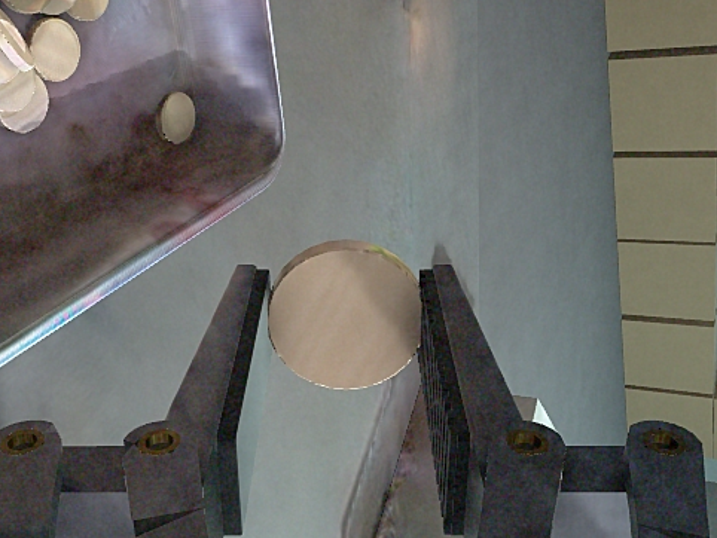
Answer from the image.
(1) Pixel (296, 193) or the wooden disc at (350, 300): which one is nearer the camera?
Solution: The wooden disc at (350, 300).
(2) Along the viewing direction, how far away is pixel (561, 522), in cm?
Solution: 11.8 centimetres.
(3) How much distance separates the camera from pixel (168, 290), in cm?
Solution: 144.5 centimetres.
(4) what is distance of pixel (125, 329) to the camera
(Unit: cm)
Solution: 135.3 centimetres.
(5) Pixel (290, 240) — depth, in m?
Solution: 1.804 metres.
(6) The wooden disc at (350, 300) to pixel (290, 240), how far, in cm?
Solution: 163.3 centimetres.
